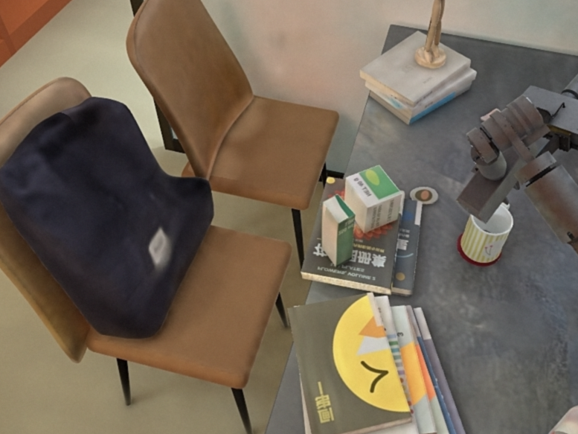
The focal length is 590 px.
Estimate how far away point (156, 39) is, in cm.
145.7
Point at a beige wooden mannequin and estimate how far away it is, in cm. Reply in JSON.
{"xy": [427, 52], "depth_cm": 142.4}
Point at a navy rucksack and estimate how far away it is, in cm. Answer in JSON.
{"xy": [90, 156], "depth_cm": 122.1}
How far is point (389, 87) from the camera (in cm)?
137.6
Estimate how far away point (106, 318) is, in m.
1.234
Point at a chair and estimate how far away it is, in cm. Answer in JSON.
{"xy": [160, 49], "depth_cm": 146.6}
